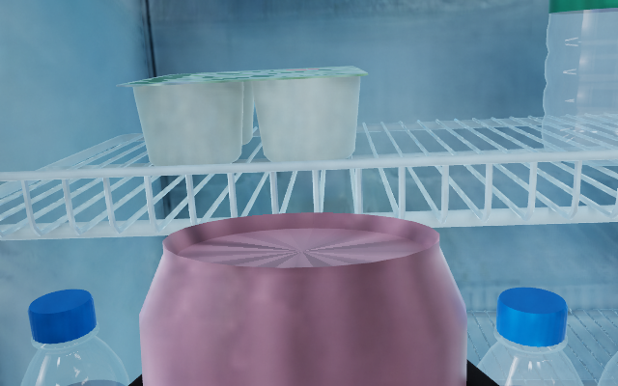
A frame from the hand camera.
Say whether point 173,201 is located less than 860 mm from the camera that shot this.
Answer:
yes
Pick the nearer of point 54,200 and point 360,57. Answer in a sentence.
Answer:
Comparing how far point 54,200 and point 360,57 are from the camera, the nearer is point 54,200.
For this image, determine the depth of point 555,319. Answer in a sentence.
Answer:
The camera is separated from point 555,319 by 249 mm.
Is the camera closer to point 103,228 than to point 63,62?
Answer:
yes
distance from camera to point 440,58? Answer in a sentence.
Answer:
The z-distance from the camera to point 440,58 is 592 mm.
